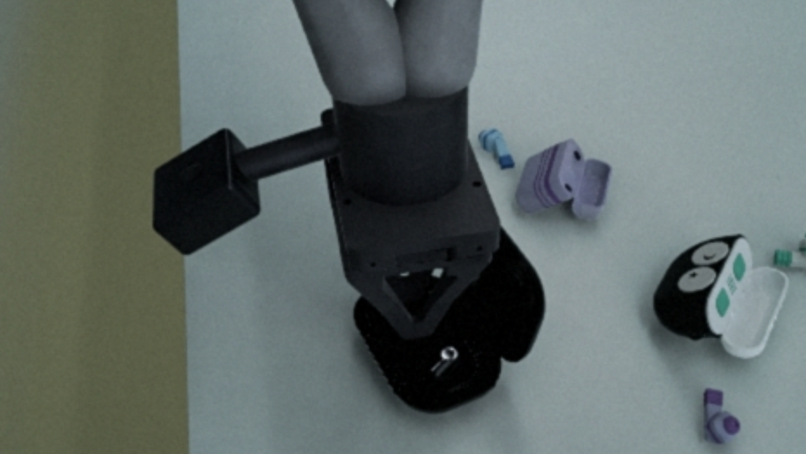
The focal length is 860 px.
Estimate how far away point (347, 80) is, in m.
0.33
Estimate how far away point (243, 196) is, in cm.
35.4
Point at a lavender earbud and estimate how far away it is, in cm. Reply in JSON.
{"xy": [715, 430], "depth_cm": 42.0}
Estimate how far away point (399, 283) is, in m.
0.46
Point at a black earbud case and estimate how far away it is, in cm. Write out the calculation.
Location: (739, 316)
Edge pixels: (669, 268), (778, 312)
Size in the image = √((778 − 669)² + (312 − 268)²) = 118 px
True size ≈ 6.3 cm
Distance = focal length × true size / size in the image = 860 × 6.3 / 118 = 45.9 cm
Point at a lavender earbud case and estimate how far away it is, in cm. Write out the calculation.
Location: (538, 181)
Edge pixels: (521, 174), (609, 182)
Size in the image = √((609 − 521)² + (182 − 174)²) = 88 px
True size ≈ 5.7 cm
Distance = focal length × true size / size in the image = 860 × 5.7 / 88 = 55.7 cm
